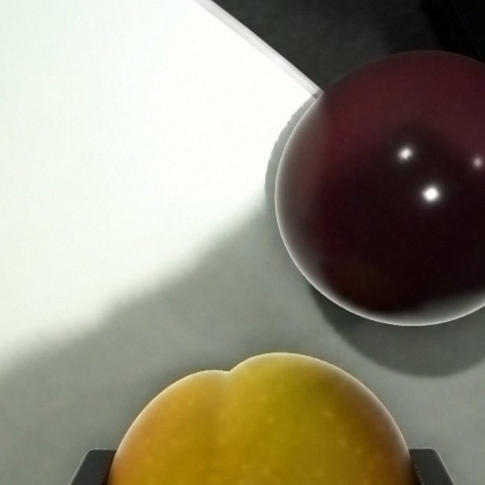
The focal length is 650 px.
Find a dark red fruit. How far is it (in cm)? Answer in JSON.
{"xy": [433, 131], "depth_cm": 10.7}
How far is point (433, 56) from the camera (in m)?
0.118
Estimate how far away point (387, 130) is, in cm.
10.9
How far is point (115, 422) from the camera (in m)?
0.165
